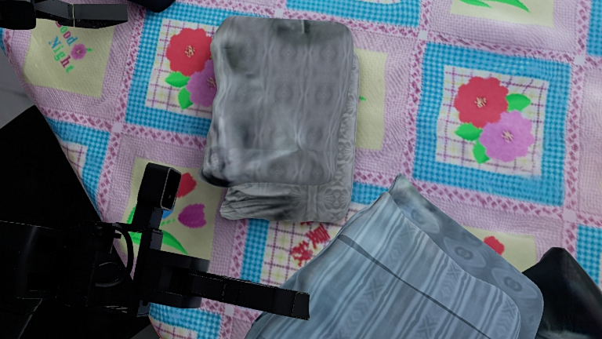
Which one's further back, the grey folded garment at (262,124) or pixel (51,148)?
pixel (51,148)
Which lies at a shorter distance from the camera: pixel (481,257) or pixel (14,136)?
pixel (481,257)
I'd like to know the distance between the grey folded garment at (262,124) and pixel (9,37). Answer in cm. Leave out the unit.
51.0
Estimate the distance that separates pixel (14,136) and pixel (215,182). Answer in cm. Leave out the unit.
74.2
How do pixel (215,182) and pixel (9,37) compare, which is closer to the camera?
pixel (215,182)
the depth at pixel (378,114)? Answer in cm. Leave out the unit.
97.3
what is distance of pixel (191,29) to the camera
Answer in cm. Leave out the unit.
104.9
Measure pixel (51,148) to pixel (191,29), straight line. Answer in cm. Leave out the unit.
55.5
